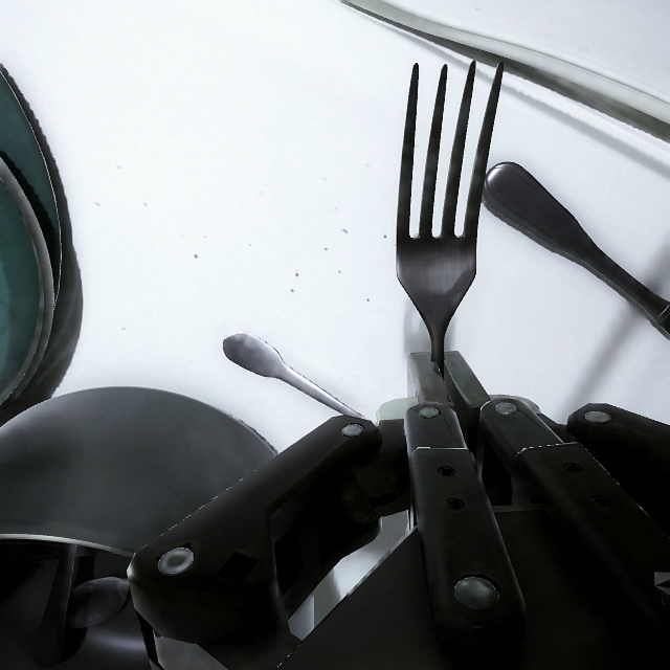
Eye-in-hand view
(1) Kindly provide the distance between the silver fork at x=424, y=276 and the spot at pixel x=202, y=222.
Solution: around 13.3 cm
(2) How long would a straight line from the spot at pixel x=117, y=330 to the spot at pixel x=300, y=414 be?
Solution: around 10.0 cm
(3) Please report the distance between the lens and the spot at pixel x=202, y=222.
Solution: around 25.1 cm
